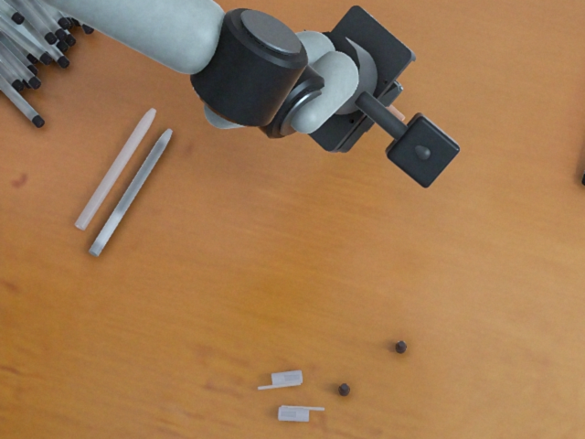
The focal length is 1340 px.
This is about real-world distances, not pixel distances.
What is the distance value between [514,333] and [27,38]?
0.495 meters

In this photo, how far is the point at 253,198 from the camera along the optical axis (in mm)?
1144

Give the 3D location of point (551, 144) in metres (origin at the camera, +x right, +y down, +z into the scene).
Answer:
(0.224, -0.064, 1.163)

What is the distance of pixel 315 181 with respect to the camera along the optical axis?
1150mm

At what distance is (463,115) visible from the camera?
1.175 metres

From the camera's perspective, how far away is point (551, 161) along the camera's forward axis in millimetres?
1157

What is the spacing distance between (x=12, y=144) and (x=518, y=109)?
0.443 meters

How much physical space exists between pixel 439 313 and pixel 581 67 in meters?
0.270

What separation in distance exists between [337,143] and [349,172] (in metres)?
0.106

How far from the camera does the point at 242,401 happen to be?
107.1cm

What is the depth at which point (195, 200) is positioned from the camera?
1.143 meters

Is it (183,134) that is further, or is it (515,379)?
(183,134)

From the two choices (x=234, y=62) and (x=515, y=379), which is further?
(x=515, y=379)

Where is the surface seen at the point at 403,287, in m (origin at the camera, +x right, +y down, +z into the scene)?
(0.092, 0.056, 1.110)

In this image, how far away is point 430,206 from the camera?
1.140 meters

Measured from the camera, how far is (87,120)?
1.175m

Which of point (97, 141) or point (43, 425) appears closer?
point (43, 425)
